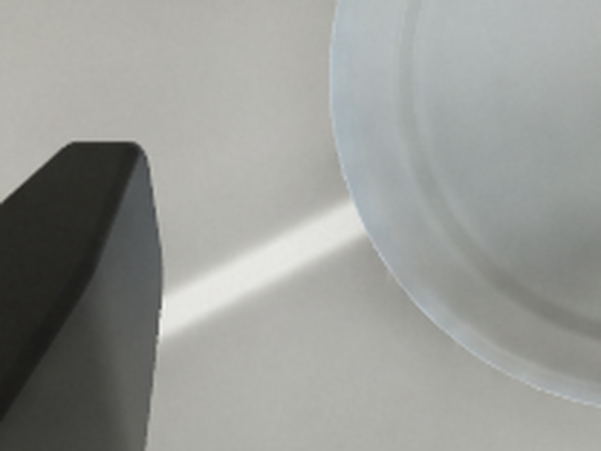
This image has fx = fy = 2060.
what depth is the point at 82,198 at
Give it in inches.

4.2 inches

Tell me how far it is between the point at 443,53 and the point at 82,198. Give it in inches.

1.0 inches

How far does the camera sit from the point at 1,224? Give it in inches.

4.1 inches

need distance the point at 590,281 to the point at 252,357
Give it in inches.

2.1 inches

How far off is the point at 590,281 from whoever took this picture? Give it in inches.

4.8 inches

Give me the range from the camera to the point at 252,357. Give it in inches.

6.7 inches

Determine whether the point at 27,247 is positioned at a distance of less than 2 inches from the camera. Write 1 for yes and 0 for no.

0

